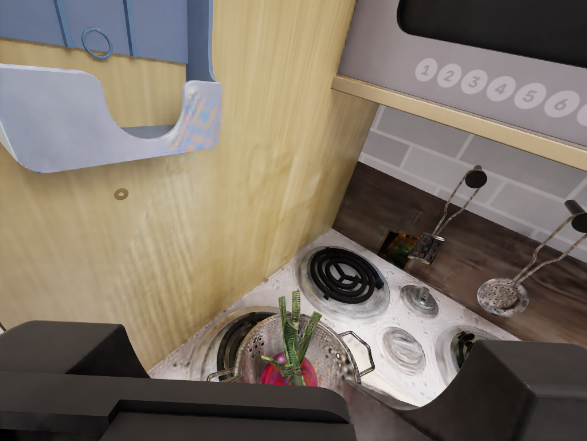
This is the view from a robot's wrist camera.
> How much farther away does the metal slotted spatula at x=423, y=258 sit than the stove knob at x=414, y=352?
5.4cm
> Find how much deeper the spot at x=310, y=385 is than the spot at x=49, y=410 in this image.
16.2cm
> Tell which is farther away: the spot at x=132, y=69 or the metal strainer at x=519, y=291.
the metal strainer at x=519, y=291
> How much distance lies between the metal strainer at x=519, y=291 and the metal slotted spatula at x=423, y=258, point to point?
9.9cm
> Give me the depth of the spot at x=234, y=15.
11.9cm
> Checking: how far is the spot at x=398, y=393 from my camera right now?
23.3cm
